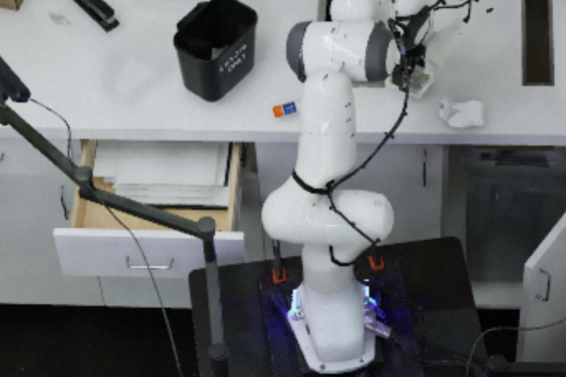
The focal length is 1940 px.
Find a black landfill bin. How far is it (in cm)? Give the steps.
Pixel: (214, 25)
Edge pixels: (173, 46), (254, 51)
Apparent size = √((254 - 173)² + (51 - 46)²) = 81 px
True size ≈ 18.6 cm
Distance = focal length × true size / apparent size = 1940 × 18.6 / 81 = 445.5 cm
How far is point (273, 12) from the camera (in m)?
4.56
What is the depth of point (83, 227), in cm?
441.5
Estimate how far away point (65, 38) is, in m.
4.55
